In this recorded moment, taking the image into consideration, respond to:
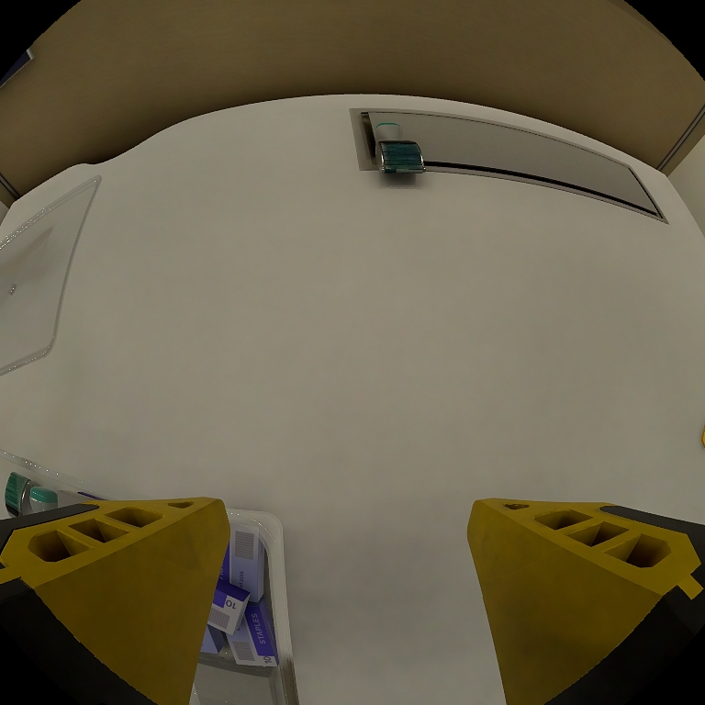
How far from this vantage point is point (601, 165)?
29.0cm

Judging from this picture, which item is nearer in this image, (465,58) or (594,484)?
(594,484)

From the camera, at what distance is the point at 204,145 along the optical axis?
0.891ft

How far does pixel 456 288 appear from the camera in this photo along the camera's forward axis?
21.1 centimetres

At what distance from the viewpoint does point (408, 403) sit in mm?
185

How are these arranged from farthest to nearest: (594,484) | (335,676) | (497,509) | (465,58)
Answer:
(465,58) > (594,484) > (335,676) > (497,509)

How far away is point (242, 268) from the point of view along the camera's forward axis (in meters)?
0.21

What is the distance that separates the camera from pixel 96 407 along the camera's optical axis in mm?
178

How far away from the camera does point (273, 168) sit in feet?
0.82

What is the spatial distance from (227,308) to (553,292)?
0.26 meters

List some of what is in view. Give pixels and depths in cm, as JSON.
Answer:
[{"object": "cable hatch lid", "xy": [439, 147], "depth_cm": 26.6}, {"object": "teal stamp", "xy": [409, 157], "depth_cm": 22.4}]

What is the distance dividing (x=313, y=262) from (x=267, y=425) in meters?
0.12

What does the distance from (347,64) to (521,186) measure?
0.926 feet

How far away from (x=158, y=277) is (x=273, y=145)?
0.18 metres

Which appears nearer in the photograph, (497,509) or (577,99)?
(497,509)

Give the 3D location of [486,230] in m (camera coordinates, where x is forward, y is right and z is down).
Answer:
(0.230, 0.115, -0.104)

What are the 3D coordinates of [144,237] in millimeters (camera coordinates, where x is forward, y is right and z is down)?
(227, -195, -108)

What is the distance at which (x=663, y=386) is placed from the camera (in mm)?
188
